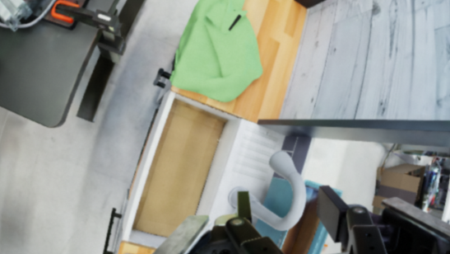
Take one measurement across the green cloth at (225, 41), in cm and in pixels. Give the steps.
Physical size ≈ 17.3 cm
Edge pixels: (184, 28), (259, 53)
Size in the image = √((259 − 184)² + (53 − 28)²) = 79 px
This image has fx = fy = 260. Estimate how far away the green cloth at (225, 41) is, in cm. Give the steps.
Depth = focal length × physical size / size in the image = 260 × 17.3 / 79 = 56.9 cm
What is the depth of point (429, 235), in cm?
8.1
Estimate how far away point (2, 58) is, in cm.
27.4
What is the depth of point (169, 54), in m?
1.058
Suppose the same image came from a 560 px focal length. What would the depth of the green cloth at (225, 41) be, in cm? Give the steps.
Depth = focal length × physical size / size in the image = 560 × 17.3 / 79 = 122.6 cm
